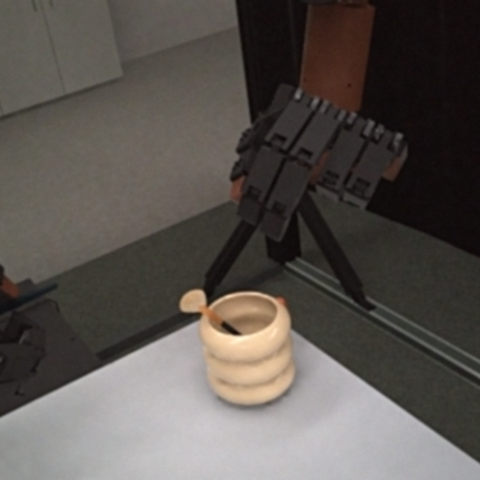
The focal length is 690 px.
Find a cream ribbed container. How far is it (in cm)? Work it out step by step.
Pixel: (257, 360)
Edges: (241, 292), (252, 403)
Span in the image = sqrt((252 - 241)**2 + (403 - 292)**2) = 112 px
Physical span ~ 13.3 cm
Distance = focal length * physical span / span in the image = 690 * 13.3 / 112 = 81.9 cm
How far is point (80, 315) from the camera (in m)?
2.182
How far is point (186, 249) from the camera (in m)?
2.424
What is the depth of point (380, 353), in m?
1.795
